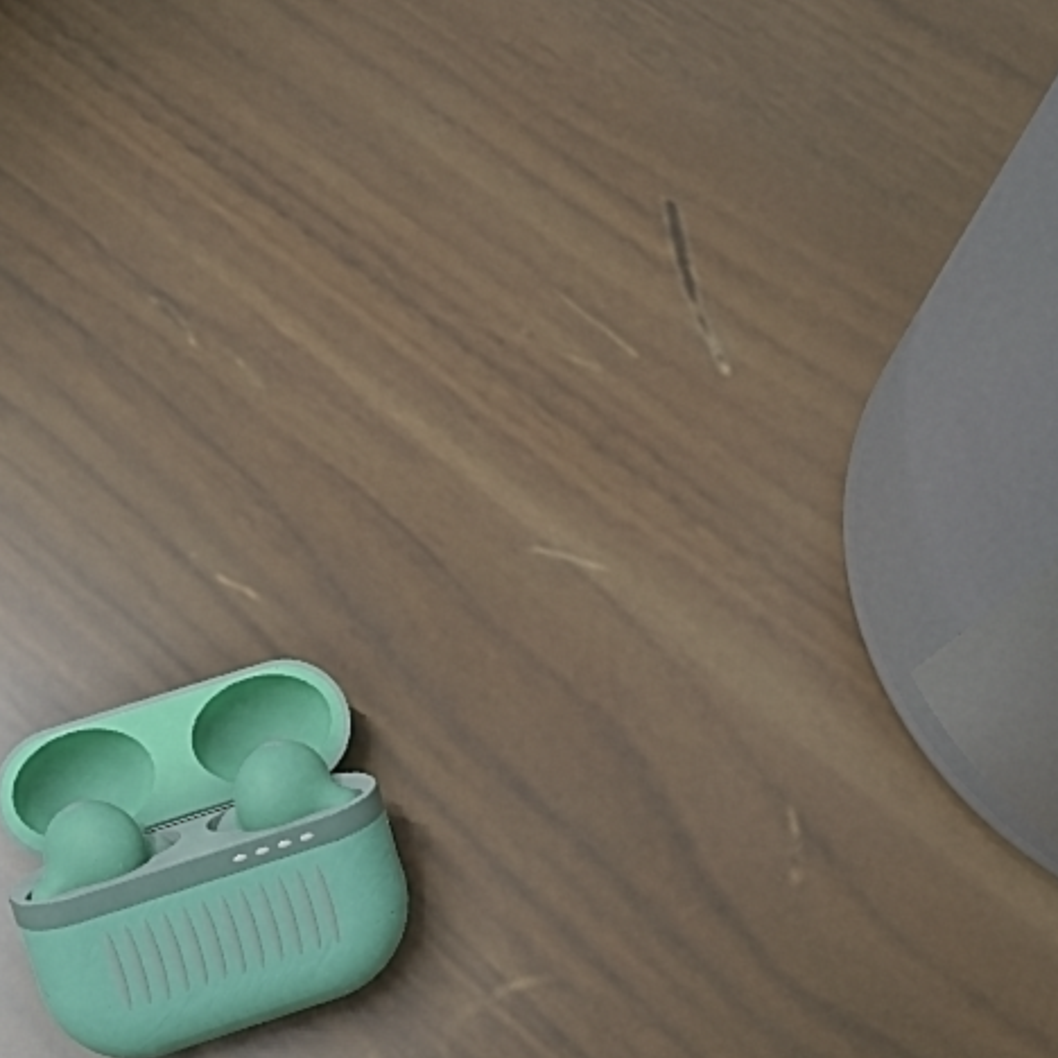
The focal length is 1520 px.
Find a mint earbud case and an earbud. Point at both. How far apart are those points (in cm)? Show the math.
Mint earbud case: pixel (145, 952), depth ≈ 22.9 cm
Earbud: pixel (107, 835), depth ≈ 22.9 cm
Offset in the image plane ≈ 1.9 cm
Depth offset = 22.9 - 22.9 = 0.0 cm
Distance = sqrt(offset in the image plane^2 + depth offset^2) = sqrt(1.9^2 + 0.0^2) = 1.9 cm
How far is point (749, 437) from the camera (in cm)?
28.2
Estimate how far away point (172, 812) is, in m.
0.249
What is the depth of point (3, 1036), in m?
0.249
